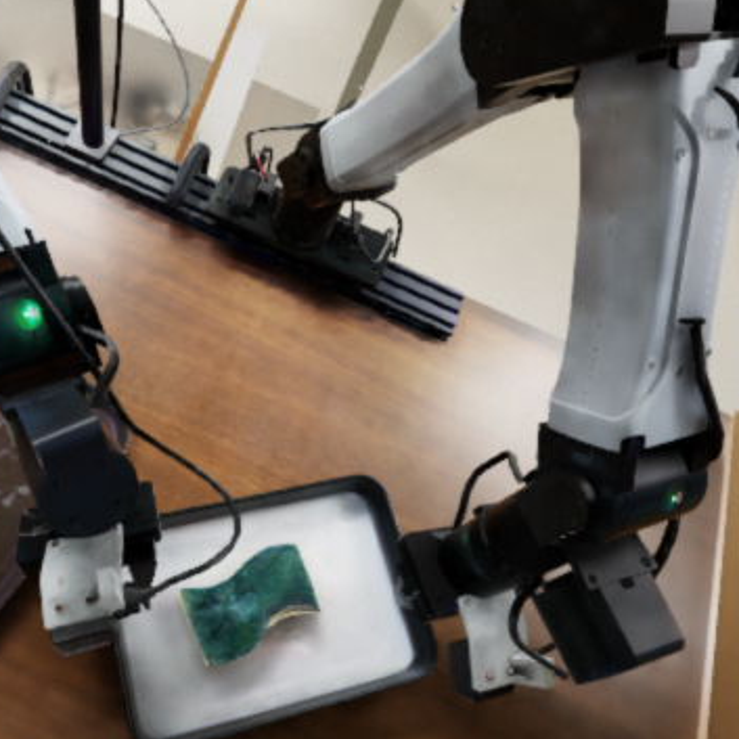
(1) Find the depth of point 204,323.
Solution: 64.6 cm, roughly.
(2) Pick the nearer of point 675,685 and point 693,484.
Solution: Point 693,484 is nearer.
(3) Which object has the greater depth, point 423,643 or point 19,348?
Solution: My answer is point 423,643.
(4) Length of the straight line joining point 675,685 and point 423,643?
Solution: Approximately 27.9 cm.
